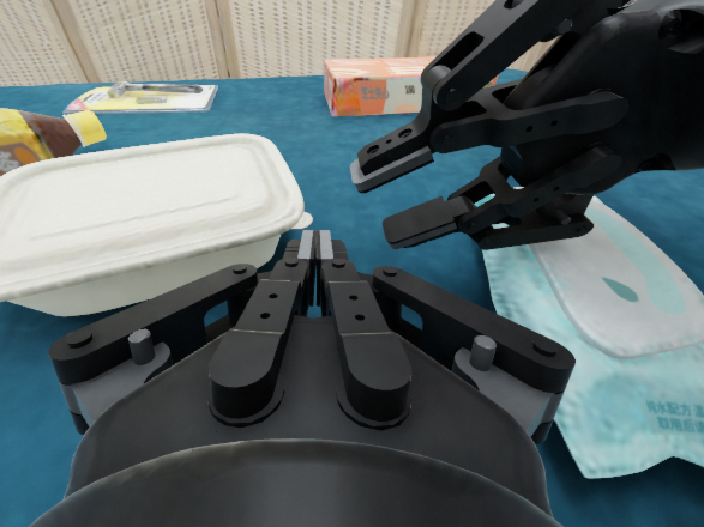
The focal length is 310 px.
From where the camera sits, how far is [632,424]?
0.149 metres

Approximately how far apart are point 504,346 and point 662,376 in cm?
12.8

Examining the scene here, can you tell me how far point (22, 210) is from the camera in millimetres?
154

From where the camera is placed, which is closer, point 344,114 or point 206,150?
point 206,150

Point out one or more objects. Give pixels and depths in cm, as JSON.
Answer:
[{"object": "razor package", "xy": [168, 102], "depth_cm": 38.5}]

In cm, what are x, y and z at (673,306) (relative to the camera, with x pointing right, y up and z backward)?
(15.9, -1.8, -17.9)

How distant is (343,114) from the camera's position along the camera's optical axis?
0.397 metres

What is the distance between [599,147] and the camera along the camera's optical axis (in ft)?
0.465

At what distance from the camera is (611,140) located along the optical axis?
0.466 ft

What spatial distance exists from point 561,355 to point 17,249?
227 mm

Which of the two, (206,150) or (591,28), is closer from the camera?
(591,28)

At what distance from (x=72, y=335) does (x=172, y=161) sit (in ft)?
0.573

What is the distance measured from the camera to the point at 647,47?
0.114 meters

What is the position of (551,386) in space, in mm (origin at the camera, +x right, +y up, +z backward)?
(44, -27, -79)

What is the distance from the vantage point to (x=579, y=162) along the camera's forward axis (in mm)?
144

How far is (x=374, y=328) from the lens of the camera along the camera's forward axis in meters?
0.076

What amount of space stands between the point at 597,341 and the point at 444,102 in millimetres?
131
